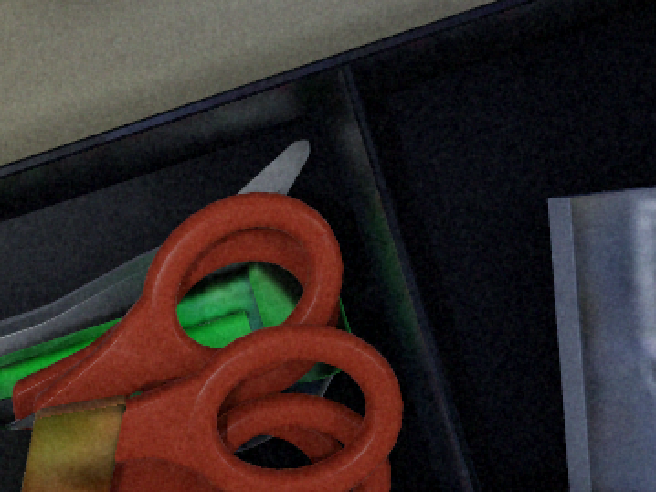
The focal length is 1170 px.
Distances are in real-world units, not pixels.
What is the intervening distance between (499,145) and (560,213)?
15 mm

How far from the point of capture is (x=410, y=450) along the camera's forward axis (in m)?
0.192

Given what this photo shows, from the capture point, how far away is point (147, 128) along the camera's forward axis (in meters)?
0.152

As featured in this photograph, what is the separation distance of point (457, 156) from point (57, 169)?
6.6 centimetres

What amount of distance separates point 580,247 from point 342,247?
36 mm

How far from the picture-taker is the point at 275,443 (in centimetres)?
19.0

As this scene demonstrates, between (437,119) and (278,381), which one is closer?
(278,381)

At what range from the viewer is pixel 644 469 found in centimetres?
18.2

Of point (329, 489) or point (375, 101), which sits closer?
point (329, 489)

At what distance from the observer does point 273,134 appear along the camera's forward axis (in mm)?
188

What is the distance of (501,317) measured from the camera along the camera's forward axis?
0.632 ft

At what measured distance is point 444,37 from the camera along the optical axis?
6.30 inches

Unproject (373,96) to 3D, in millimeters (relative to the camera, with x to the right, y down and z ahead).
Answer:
(7, -23, 189)

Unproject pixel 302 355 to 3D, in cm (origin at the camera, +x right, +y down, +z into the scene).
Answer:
(-0.3, 1.5, 15.7)

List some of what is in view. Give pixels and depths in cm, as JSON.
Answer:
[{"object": "orange scissors", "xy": [28, 469], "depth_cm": 15.2}]

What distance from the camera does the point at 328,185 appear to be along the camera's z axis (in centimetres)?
18.9

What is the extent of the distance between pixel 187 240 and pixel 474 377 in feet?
0.197
